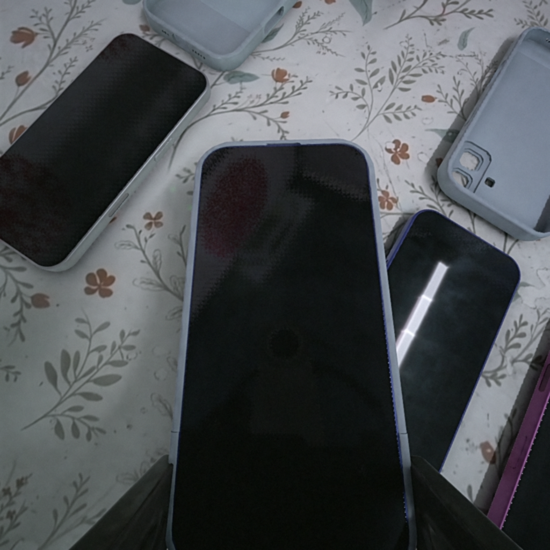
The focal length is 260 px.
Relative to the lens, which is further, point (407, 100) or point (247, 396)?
point (407, 100)

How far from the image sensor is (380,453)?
0.259 ft

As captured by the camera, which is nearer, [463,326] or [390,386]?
[390,386]

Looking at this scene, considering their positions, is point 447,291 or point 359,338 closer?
point 359,338

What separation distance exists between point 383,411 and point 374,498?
0.024 meters

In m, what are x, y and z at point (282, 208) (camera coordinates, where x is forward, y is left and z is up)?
(0.102, -0.003, 0.027)

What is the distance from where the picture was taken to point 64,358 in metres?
0.133

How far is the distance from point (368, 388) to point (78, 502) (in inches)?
5.85

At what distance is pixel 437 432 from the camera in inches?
5.05

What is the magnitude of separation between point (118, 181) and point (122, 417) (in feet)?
0.411

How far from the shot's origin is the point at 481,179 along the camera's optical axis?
162 mm

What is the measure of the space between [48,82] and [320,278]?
8.42 inches

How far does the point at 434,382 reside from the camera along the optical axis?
0.132m

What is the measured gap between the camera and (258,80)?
170mm

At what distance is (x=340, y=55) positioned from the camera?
0.178 m

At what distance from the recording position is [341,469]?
0.078 m

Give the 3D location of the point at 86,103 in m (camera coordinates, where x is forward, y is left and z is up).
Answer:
(0.151, 0.111, 0.101)
